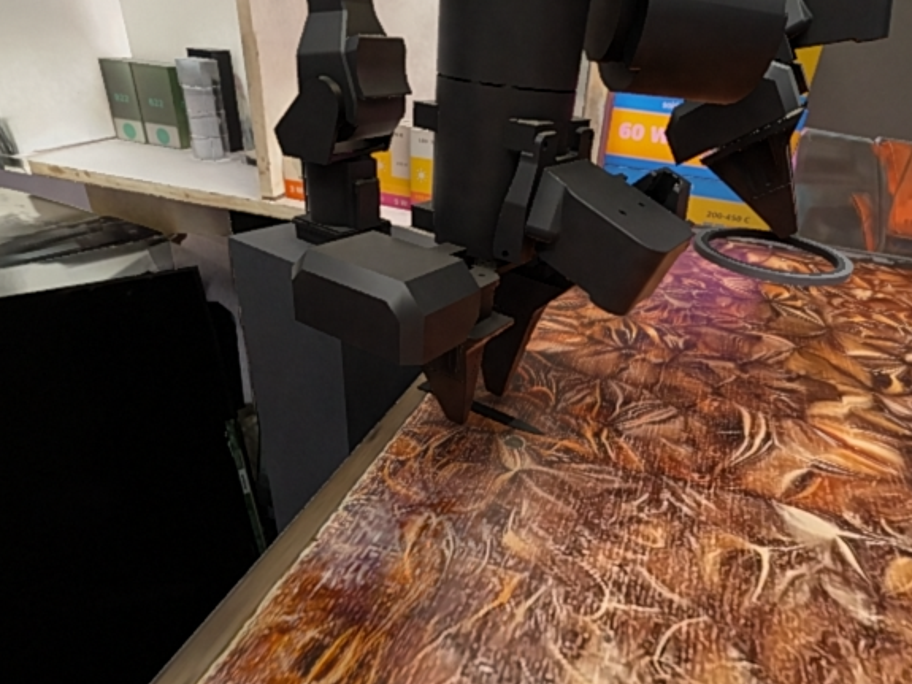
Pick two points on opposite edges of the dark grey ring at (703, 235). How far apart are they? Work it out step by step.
Actual size ~ 8.9 cm
Edges: (693, 239), (851, 273)
Apparent size = sqrt((851 - 693)**2 + (273 - 239)**2) = 162 px
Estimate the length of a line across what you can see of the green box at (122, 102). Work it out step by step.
Actual size ~ 13.7 cm
Edges: (119, 139), (127, 57)
Apparent size = sqrt((127 - 119)**2 + (139 - 57)**2) = 82 px
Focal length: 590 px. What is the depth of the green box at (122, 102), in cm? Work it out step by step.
Distance = focal length * actual size / apparent size = 590 * 13.7 / 82 = 98.6 cm
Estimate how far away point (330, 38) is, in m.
0.43
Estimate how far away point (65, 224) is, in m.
1.05
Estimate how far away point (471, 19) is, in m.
0.21
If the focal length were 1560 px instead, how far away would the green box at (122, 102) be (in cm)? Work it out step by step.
Distance = focal length * actual size / apparent size = 1560 * 13.7 / 82 = 260.6 cm
